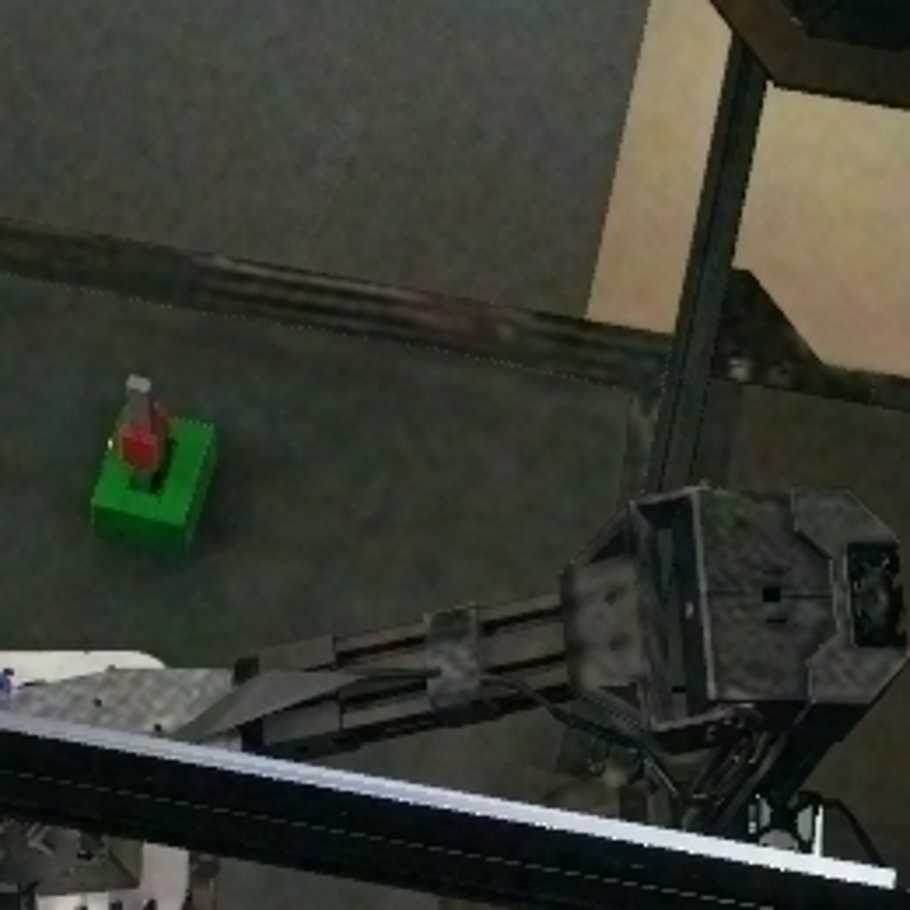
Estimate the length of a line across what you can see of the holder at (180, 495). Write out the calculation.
True size ≈ 5.2 cm
Edges: (101, 466), (206, 497)
Apparent size = √((206 - 101)² + (497 - 466)²) = 109 px
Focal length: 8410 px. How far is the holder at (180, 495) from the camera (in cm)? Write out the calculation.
Depth = focal length · true size / apparent size = 8410 · 5.2 / 109 = 401.2 cm
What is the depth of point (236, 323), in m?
3.87
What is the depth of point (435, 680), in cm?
333.6
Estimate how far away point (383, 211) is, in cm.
472.3
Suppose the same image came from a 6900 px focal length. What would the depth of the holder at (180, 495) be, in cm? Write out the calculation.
Depth = focal length · true size / apparent size = 6900 · 5.2 / 109 = 329.2 cm
